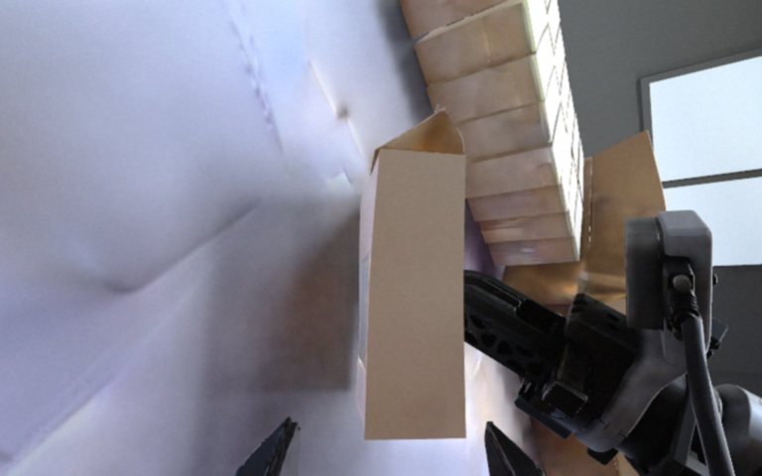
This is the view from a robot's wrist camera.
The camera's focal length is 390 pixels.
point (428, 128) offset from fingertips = Right: 1.7 centimetres, up: 7.1 centimetres, forward: 8.8 centimetres
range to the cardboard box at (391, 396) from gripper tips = 1.3 centimetres
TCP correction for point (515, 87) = Right: 10.2 centimetres, up: 7.0 centimetres
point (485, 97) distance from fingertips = 27.5 centimetres
